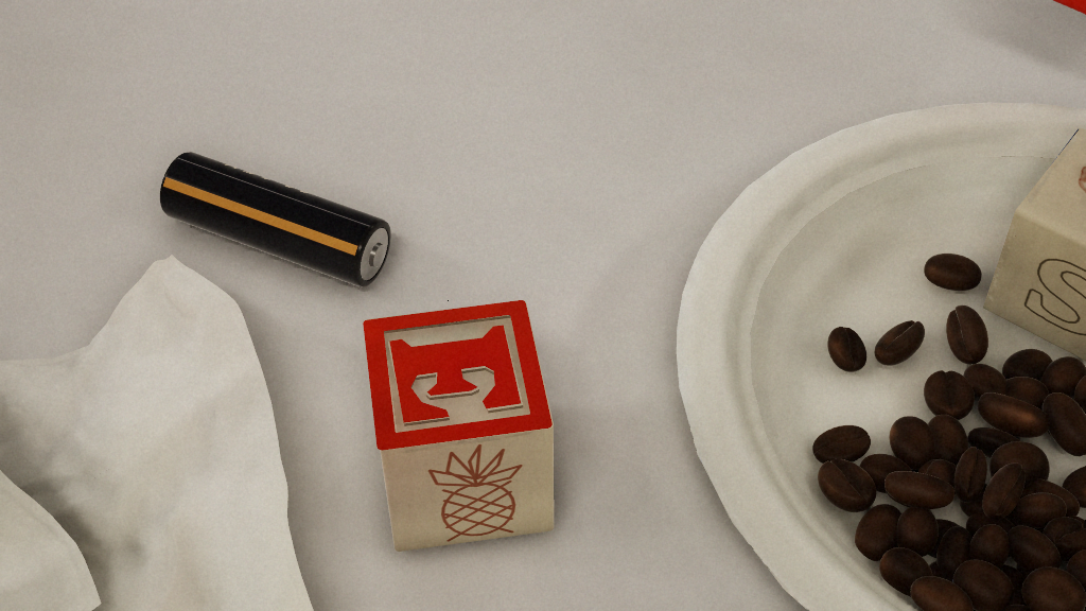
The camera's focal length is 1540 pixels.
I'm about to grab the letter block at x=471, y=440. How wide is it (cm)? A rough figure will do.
3 cm.

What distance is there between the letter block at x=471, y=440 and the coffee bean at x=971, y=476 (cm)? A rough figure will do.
9 cm.

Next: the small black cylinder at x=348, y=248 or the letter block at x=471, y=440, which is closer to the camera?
The letter block.

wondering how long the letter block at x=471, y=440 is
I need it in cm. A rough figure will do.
4 cm.

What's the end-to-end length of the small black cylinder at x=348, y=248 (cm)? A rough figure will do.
5 cm.

